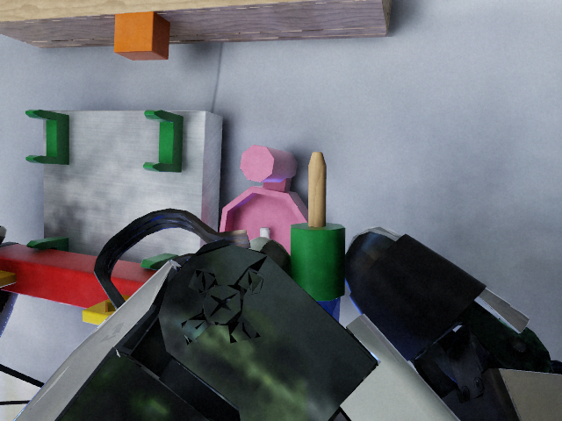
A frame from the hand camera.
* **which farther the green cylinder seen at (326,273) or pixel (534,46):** pixel (534,46)
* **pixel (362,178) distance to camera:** 205 mm
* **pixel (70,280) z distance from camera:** 200 mm
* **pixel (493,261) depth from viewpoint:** 186 mm
